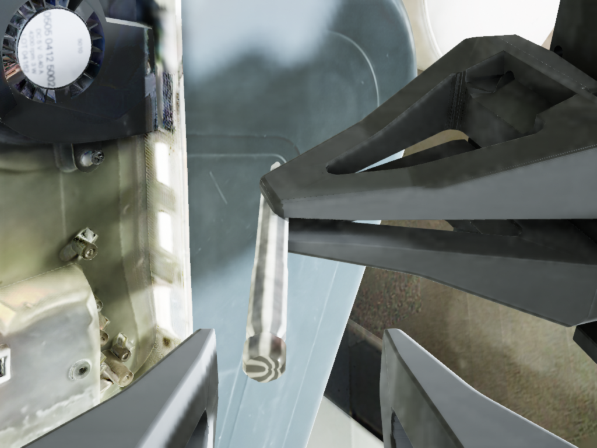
<question>How far is the point at (342, 57) from the small silver screwdriver located at (271, 254)?</question>
<answer>Going straight from the point at (342, 57) to the small silver screwdriver located at (271, 254) covers 16.1 cm.</answer>
<question>the camera and the point at (298, 190) less than 7 cm apart? Answer yes or no.</question>
<answer>No</answer>
<question>Determine the distance from the point at (339, 187) to the point at (445, 151).</question>
<answer>The direct distance between the point at (339, 187) and the point at (445, 151) works out to 6.1 cm.</answer>
<question>Does the camera see the point at (339, 187) from a shorter distance than the point at (466, 14)? Answer yes or no.</question>
<answer>Yes</answer>
